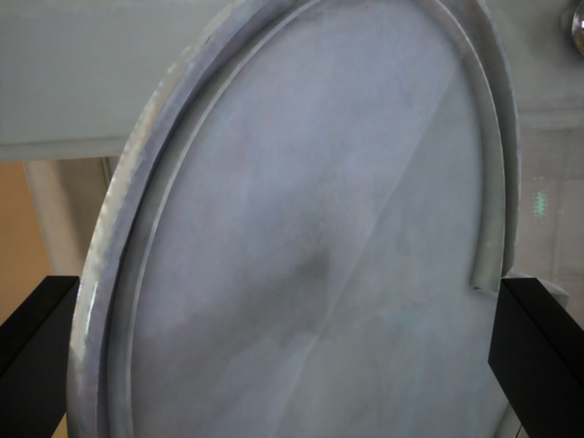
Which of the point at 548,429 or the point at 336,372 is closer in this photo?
the point at 548,429

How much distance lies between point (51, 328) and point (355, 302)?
0.079 meters

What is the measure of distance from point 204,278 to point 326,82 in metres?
0.047

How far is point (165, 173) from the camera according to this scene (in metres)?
0.078

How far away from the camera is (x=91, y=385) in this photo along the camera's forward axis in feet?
0.226

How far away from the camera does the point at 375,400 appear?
0.165 meters

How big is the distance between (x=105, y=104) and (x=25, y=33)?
4.3 cm

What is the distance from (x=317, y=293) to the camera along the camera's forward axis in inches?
5.24

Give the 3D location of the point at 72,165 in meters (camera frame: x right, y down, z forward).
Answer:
(-0.231, -0.057, 0.569)

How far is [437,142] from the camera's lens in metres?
0.155

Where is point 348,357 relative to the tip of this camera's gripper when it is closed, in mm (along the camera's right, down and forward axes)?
(16, 21, 23)

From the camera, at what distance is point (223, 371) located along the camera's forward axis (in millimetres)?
109

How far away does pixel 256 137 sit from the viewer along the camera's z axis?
9.9cm

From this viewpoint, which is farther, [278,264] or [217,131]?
[278,264]

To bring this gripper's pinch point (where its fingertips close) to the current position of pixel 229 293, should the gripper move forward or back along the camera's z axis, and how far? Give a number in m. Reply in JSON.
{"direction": "back", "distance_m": 0.020}

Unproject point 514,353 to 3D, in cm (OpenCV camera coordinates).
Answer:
(4.2, 2.6, 10.4)

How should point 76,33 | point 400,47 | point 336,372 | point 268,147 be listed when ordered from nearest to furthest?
point 268,147
point 400,47
point 336,372
point 76,33

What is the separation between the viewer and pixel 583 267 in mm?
579

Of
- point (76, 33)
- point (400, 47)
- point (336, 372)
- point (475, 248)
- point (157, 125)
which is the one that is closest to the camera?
point (157, 125)

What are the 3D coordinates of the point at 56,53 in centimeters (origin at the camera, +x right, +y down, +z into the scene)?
(-10.3, -7.2, 23.7)

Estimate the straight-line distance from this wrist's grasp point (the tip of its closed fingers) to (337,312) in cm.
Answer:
2.1

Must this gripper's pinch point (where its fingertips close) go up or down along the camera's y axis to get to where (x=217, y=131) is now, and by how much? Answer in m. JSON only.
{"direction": "up", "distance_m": 0.031}

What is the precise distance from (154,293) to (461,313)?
13.4 centimetres

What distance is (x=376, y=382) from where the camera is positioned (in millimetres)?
163

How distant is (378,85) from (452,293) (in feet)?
0.287

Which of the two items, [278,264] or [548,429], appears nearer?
[548,429]
